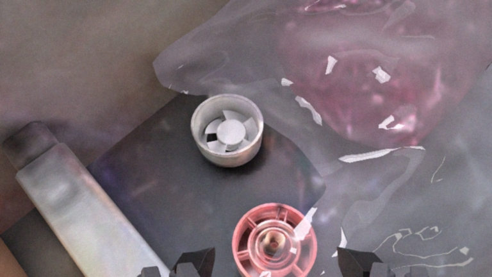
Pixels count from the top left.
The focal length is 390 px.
Determine if point (90, 244) is positioned left of the end effector. True or false? True.
From this vantage point, how far off is point (56, 234) (inches)? 10.6 in.
Is 10 in more than the distance from the fingertips to point (63, 239)? True or false? True.
How far in front of the tool tip does point (90, 244) sit along the approach axis, ignoring sideways offset (inches)? 1.1 in.
Which way to point (56, 234) from the tool tip, left or right? Left.
